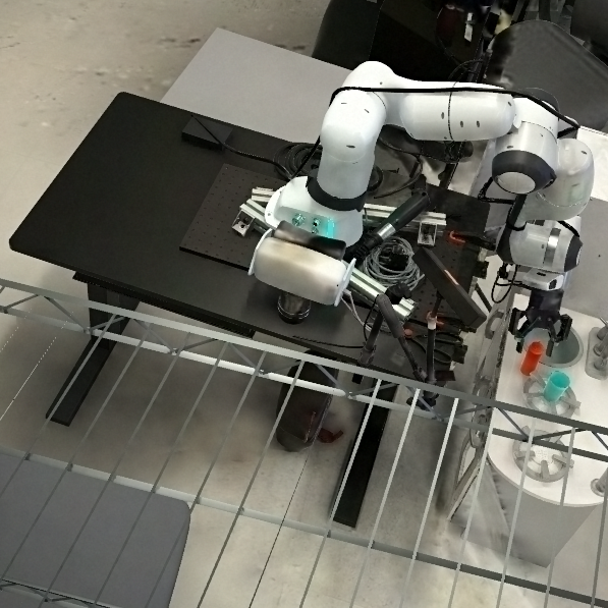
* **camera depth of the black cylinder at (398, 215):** 2.10 m.
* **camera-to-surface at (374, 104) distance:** 1.77 m.
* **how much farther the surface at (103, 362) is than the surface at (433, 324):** 1.03 m.
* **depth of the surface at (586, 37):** 3.20 m.
